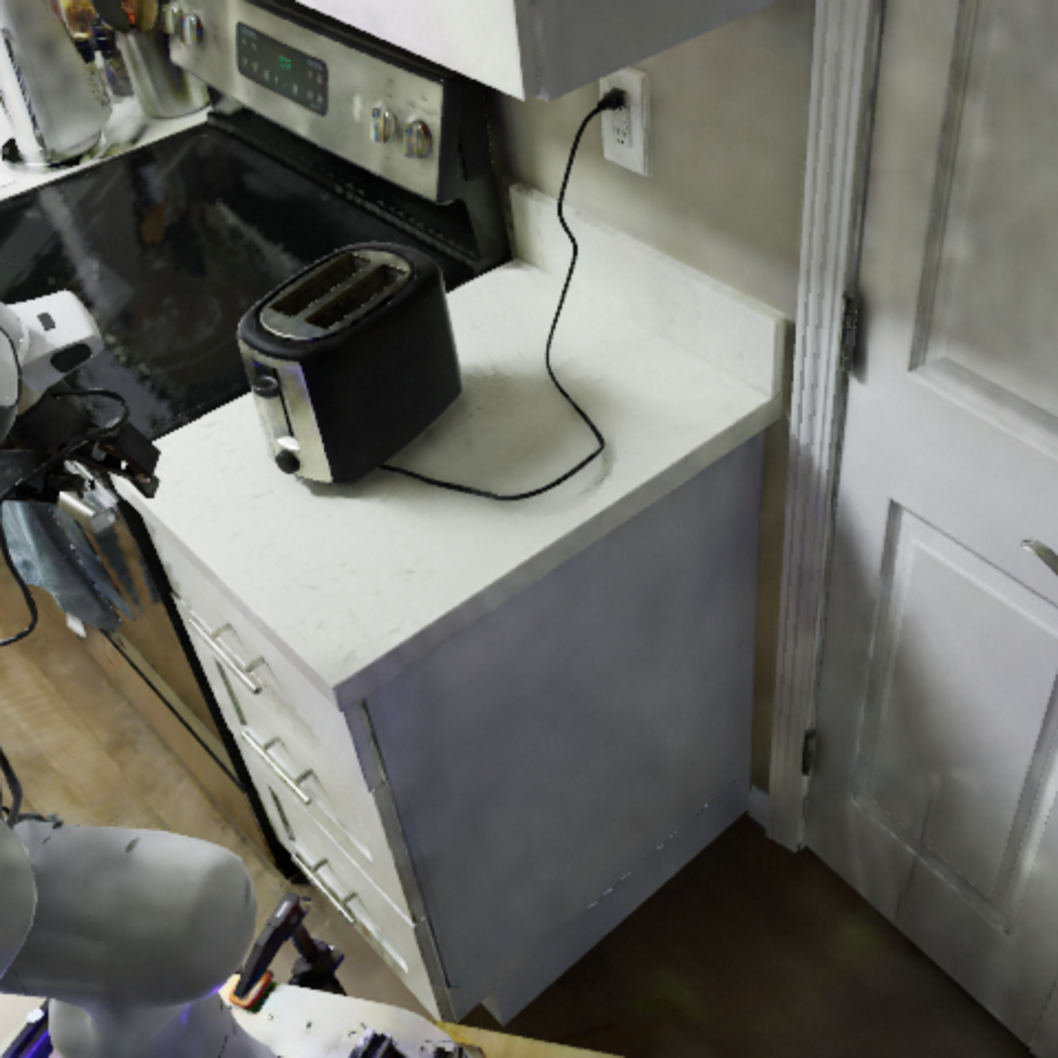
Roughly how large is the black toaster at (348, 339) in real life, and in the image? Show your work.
Real size ≈ 25.0 cm
Endpoints: (326, 255), (381, 464)
Size in the image = √((381 - 326)² + (464 - 255)²) = 216 px
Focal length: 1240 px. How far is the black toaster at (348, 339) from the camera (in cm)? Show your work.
Distance = focal length · real size / size in the image = 1240 · 25.0 / 216 = 143.5 cm
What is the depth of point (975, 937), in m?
1.77
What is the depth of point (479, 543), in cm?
134.6
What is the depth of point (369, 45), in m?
1.66
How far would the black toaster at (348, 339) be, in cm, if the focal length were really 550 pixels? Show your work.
Distance = focal length · real size / size in the image = 550 · 25.0 / 216 = 63.7 cm
